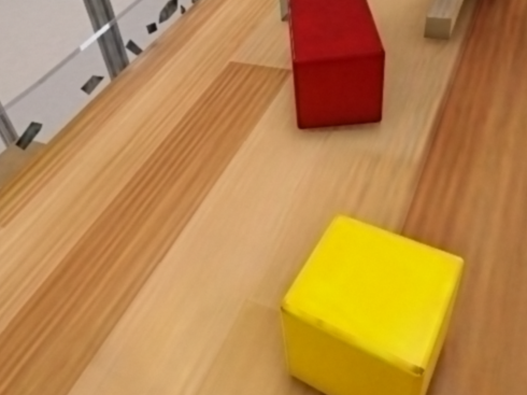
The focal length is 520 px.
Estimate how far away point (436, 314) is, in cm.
9.9
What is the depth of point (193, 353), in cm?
13.4
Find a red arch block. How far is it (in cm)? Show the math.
Pixel: (354, 96)
Opposite edges: (291, 55), (383, 47)
Size in the image = √((383 - 291)² + (55 - 47)²) = 92 px
True size ≈ 3.0 cm
Distance = focal length · true size / size in the image = 520 · 3.0 / 92 = 17.0 cm
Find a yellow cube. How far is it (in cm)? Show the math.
Pixel: (357, 273)
Opposite edges: (285, 294), (440, 350)
Size in the image = √((440 - 285)² + (350 - 294)²) = 165 px
True size ≈ 3.1 cm
Distance = focal length · true size / size in the image = 520 · 3.1 / 165 = 9.8 cm
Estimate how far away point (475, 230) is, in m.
0.147
